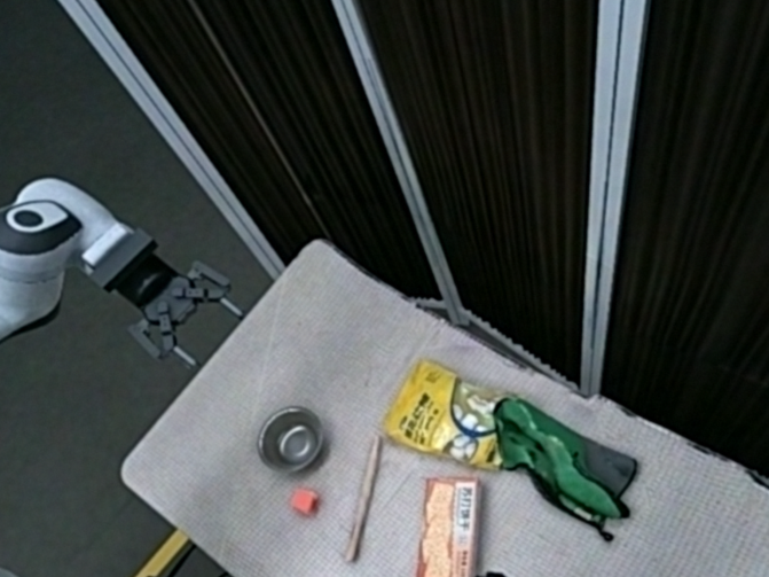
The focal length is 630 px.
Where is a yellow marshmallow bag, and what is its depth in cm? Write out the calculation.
Position in the image: (441, 420)
Opposite edges: (438, 456), (464, 379)
Apparent size = √((464 − 438)² + (456 − 379)²) = 81 px
Real size ≈ 15.5 cm
Distance from the camera = focal length × real size ÷ apparent size = 630 × 15.5 ÷ 81 = 120.6 cm
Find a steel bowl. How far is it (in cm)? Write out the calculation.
Position in the image: (279, 438)
Opposite edges: (264, 464), (315, 414)
Apparent size = √((315 − 264)² + (464 − 414)²) = 71 px
Real size ≈ 13.3 cm
Distance from the camera = focal length × real size ÷ apparent size = 630 × 13.3 ÷ 71 = 118.0 cm
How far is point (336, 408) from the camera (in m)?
1.28
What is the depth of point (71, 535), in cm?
203.7
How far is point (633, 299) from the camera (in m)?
1.27
